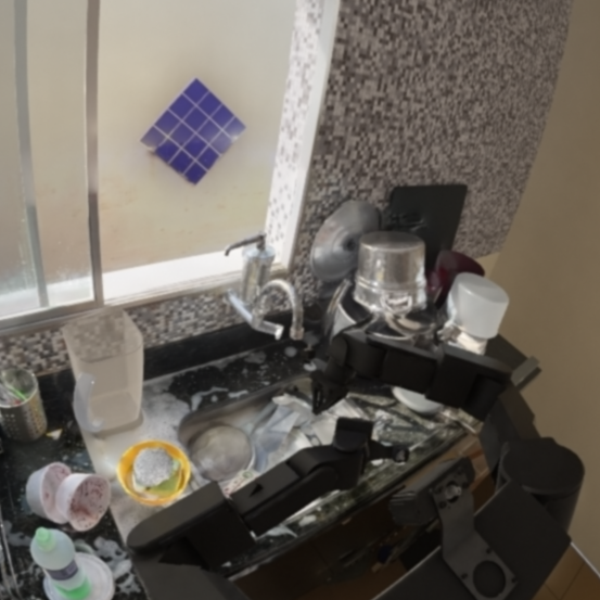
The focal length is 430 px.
Input: Which is further off, pixel (483, 563) or pixel (419, 268)?
Output: Pixel (419, 268)
Input: checking depth order, pixel (96, 559) or pixel (452, 473) nearer the camera?
Output: Pixel (452, 473)
Input: Out of pixel (519, 525) and pixel (526, 413), which one is the farther away?
Output: Pixel (526, 413)
Input: Depth estimate for pixel (368, 227), please.
Output: ~122.5 cm
Input: What's the spatial distance between pixel (419, 268) and pixel (483, 563)?
Output: ~83.3 cm
Input: How far is pixel (452, 473) located from pixel (368, 227)?
Output: ~93.5 cm
